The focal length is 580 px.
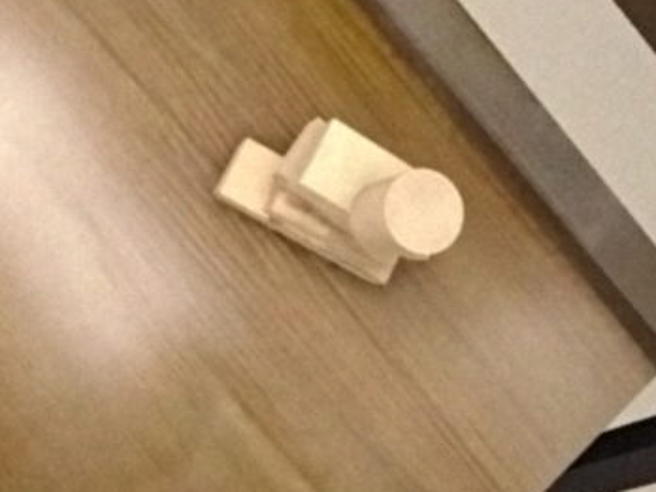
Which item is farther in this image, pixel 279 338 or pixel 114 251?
pixel 279 338

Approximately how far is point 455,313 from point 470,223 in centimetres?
4.6

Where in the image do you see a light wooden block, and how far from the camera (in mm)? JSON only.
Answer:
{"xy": [330, 232], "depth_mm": 263}

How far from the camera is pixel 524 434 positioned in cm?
32.7

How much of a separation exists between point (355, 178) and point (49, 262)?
13.9cm

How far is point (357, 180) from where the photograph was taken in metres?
0.237

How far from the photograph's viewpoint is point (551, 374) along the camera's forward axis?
0.334 meters

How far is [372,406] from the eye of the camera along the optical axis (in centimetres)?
29.8

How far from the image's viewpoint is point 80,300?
0.247m

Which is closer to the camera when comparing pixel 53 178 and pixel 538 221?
pixel 53 178

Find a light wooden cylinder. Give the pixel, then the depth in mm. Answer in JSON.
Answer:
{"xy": [430, 202], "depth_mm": 214}

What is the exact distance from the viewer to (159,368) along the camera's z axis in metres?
0.260

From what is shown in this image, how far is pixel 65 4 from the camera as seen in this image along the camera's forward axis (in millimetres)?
249

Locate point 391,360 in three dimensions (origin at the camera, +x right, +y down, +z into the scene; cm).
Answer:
(2.6, 5.5, 30.3)

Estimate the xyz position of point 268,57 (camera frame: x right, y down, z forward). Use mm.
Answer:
(-31, -94, 286)

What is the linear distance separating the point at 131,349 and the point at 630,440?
244mm

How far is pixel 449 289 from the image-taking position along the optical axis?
0.316 m

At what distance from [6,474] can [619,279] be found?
1.045ft

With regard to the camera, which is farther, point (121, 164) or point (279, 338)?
point (279, 338)
